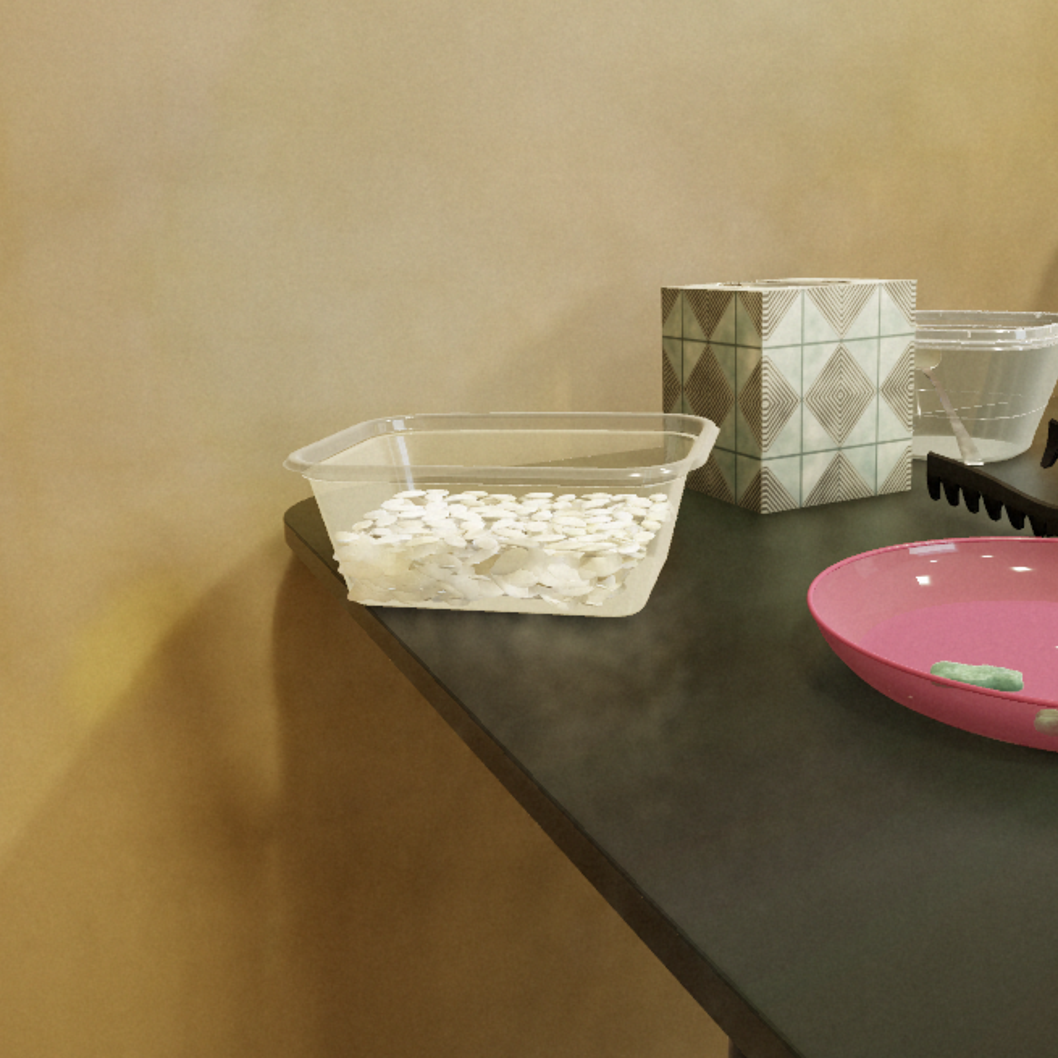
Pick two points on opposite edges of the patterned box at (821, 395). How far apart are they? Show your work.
True size ≈ 15.3 cm
Opposite edges: (662, 395), (912, 395)
Apparent size = 912 - 662 = 250 px
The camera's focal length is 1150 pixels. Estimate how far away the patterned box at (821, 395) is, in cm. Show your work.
Distance = focal length × true size / apparent size = 1150 × 15.3 / 250 = 70.4 cm
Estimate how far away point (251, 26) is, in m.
0.721
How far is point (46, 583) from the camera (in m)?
0.730
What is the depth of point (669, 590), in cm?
53.9
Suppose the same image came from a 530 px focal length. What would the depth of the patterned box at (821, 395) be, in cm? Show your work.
Distance = focal length × true size / apparent size = 530 × 15.3 / 250 = 32.4 cm
